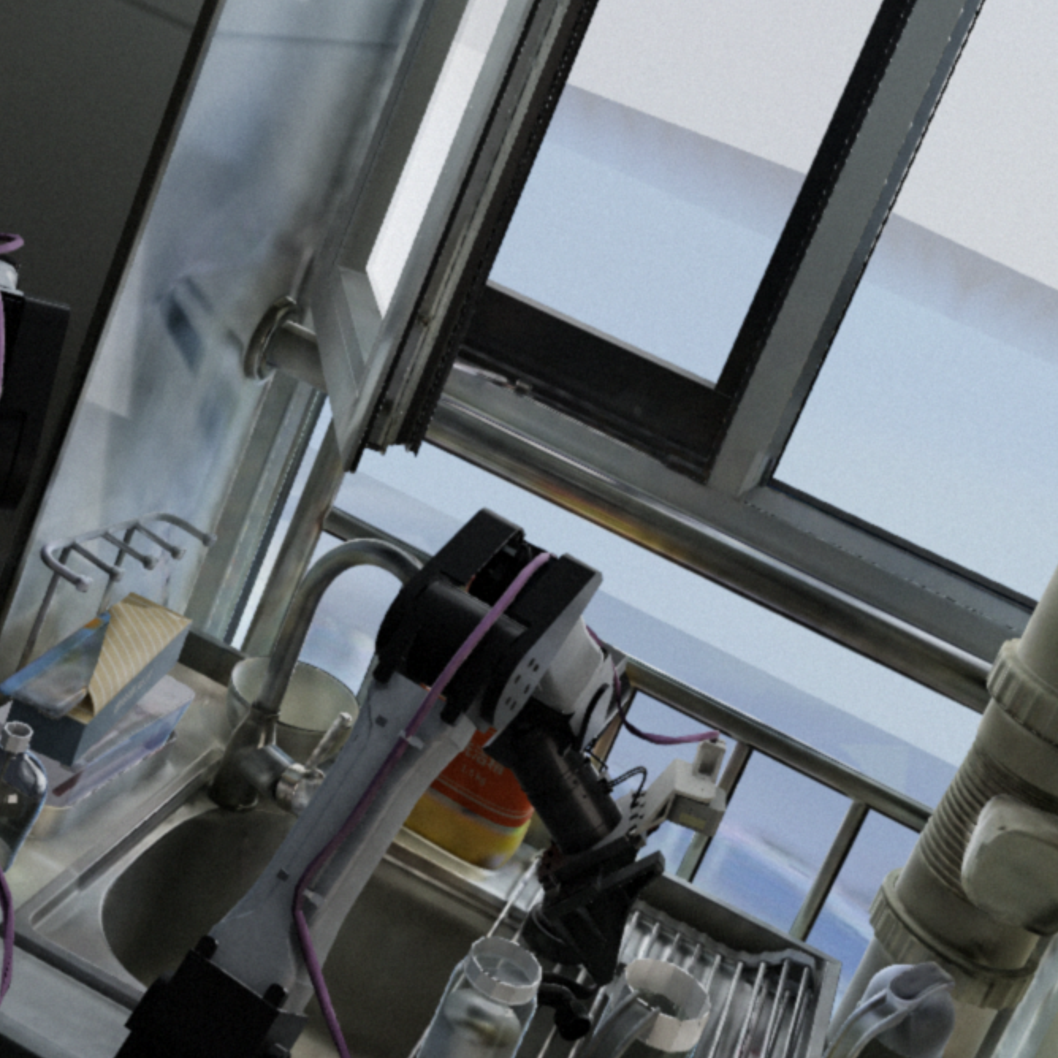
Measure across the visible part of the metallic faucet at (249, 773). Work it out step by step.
Physical size ≈ 8.4 cm
Edge pixels: (229, 811), (277, 723)
Size in the image = √((277 − 229)² + (811 − 723)²) = 100 px
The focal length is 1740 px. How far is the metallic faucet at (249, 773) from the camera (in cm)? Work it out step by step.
Distance = focal length × physical size / size in the image = 1740 × 8.4 / 100 = 146.2 cm
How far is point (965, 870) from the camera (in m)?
1.311
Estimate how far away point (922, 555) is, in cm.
165.1
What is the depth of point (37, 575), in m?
1.432
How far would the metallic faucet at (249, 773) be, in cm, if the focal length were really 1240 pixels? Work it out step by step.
Distance = focal length × physical size / size in the image = 1240 × 8.4 / 100 = 104.2 cm
